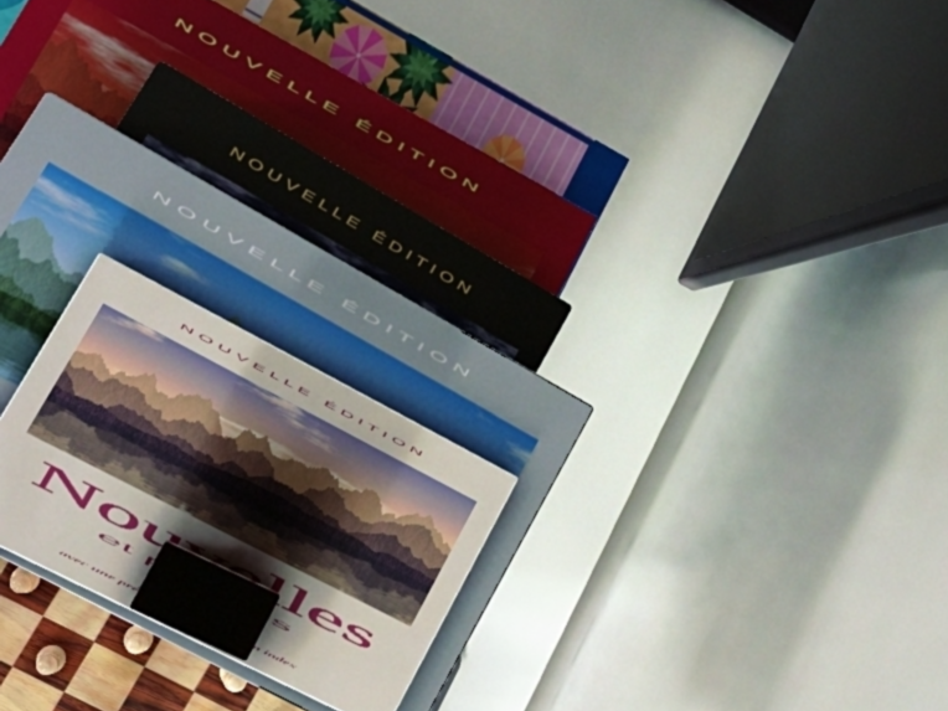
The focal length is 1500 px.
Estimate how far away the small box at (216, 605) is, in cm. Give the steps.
Physical span: about 4.5 cm
Edges: (147, 573), (263, 628)
Apparent span = sqrt((263 - 147)^2 + (628 - 573)^2) = 128 px
Depth = focal length * physical span / apparent span = 1500 * 4.5 / 128 = 52.7 cm
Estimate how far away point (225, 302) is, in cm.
56.5
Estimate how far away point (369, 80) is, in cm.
74.5
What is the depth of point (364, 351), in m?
0.578
